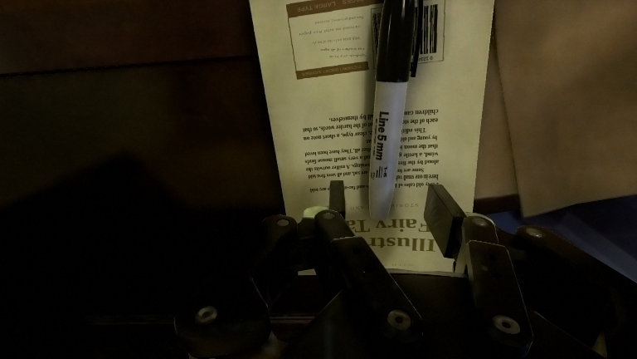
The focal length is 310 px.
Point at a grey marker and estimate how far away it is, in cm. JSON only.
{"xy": [380, 166], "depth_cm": 18.4}
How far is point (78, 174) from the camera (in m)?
0.241
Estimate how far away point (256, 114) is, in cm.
21.6
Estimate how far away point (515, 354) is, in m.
0.069
